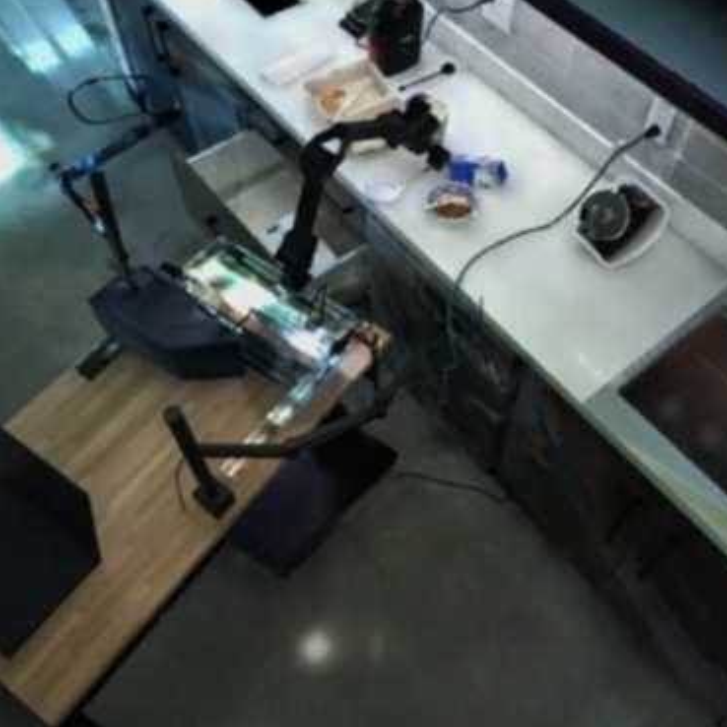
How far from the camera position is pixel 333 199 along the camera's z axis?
235.3cm

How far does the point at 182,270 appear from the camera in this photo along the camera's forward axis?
2.11 m

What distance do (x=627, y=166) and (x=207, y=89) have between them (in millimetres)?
1519

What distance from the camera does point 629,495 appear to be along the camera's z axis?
6.079 ft

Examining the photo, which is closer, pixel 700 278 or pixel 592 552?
pixel 700 278

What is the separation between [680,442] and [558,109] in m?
0.99

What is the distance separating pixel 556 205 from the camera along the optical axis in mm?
2083

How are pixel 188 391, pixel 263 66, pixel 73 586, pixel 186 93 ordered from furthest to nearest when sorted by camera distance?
pixel 186 93
pixel 263 66
pixel 188 391
pixel 73 586

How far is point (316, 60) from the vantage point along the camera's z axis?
2.41 metres

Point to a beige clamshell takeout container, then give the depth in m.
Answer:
(377, 99), 2.326 m

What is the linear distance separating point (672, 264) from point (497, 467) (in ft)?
3.03

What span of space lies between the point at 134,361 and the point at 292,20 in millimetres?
1294

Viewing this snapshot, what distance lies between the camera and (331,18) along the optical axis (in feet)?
8.36

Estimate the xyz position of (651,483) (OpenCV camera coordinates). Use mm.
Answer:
(667, 278, 1738)

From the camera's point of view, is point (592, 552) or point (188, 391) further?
point (592, 552)

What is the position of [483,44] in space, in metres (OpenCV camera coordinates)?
(0.368, -0.975, 2.290)

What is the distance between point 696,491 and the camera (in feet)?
5.36

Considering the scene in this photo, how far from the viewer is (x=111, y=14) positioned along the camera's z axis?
10.422ft
